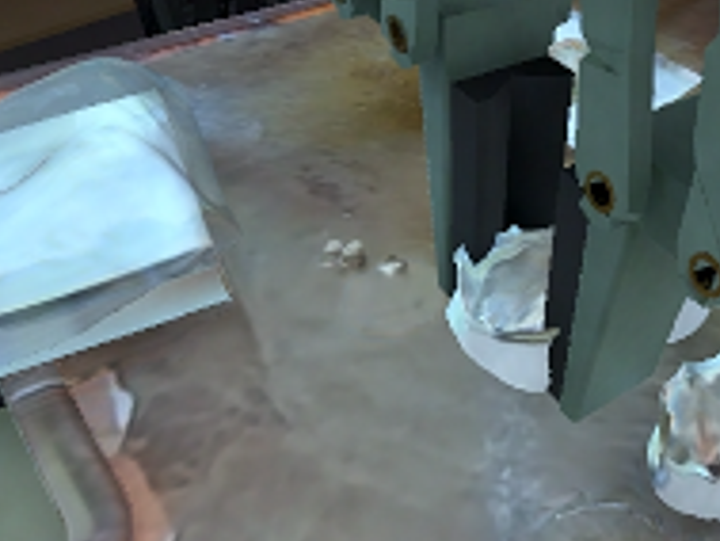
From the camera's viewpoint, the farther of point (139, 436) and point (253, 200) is point (253, 200).
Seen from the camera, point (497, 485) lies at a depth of 17.3 cm.
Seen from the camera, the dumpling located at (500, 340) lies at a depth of 14.1 cm.
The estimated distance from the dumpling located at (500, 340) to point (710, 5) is 27.1 cm.
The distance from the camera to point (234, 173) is 27.2 cm.
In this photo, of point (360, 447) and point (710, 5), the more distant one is point (710, 5).
